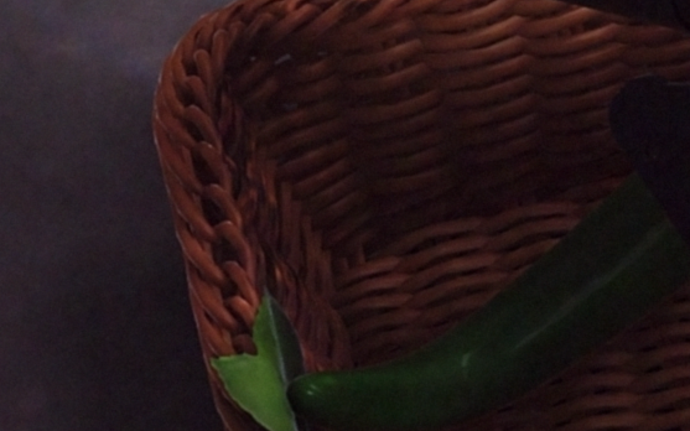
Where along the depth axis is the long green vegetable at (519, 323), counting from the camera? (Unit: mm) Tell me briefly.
Around 771 mm.
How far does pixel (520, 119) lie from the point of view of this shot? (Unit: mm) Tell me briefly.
Roughly 811 mm from the viewpoint.
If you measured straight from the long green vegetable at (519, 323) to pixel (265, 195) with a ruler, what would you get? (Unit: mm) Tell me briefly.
Looks like 63 mm.
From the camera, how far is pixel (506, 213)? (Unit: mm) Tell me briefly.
Roughly 815 mm.
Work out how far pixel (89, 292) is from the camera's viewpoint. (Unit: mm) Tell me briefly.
824 mm from the camera.
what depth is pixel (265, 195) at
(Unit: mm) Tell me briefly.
788 mm.
